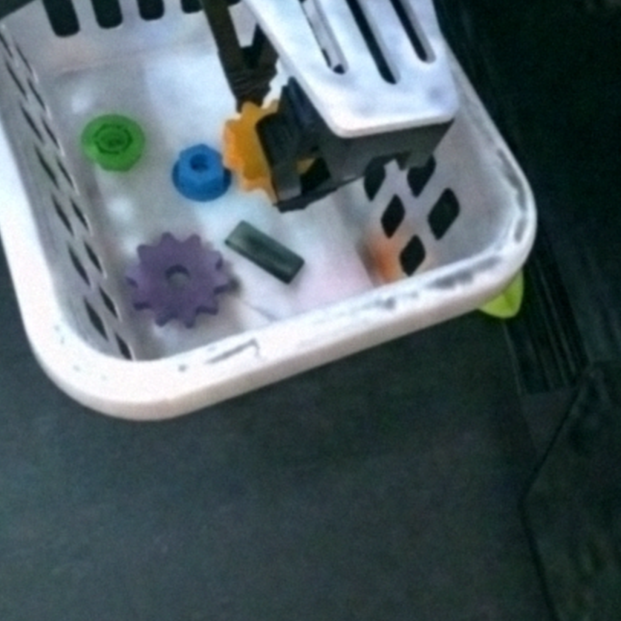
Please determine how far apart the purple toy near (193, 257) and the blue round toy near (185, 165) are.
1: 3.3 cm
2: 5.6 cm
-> 2
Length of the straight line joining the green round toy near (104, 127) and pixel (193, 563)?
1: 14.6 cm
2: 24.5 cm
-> 2
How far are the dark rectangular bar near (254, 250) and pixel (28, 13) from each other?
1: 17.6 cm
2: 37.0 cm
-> 1
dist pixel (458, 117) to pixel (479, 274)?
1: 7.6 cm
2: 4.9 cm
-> 1
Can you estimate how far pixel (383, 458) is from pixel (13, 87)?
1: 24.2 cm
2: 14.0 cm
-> 1
